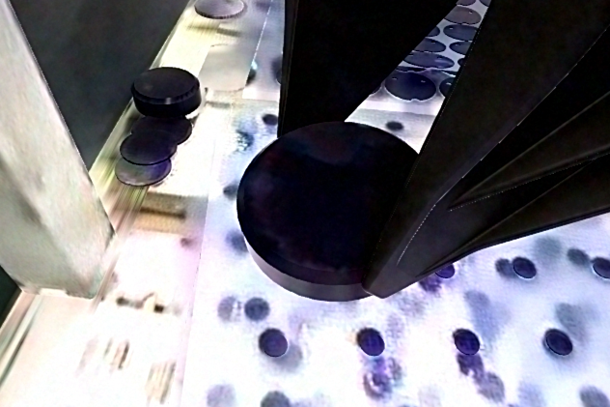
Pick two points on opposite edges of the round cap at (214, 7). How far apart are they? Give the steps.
Actual size ≈ 5.6 cm
Endpoints: (195, 7), (243, 7)
Size in the image = 243 - 195 = 48 px
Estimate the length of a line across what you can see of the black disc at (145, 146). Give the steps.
Actual size ≈ 4.4 cm
Endpoints: (119, 146), (177, 146)
Size in the image = 177 - 119 = 58 px
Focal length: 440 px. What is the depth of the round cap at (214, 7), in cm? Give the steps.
Distance from the camera = focal length * actual size / size in the image = 440 * 5.6 / 48 = 51.3 cm
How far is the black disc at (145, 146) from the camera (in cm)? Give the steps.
Distance from the camera = focal length * actual size / size in the image = 440 * 4.4 / 58 = 33.4 cm
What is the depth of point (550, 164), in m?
0.08
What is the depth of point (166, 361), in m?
0.24
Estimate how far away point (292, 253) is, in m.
0.12
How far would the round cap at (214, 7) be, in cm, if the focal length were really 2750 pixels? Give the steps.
Distance from the camera = focal length * actual size / size in the image = 2750 * 5.6 / 48 = 320.8 cm
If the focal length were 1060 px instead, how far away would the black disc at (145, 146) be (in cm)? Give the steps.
Distance from the camera = focal length * actual size / size in the image = 1060 * 4.4 / 58 = 80.4 cm
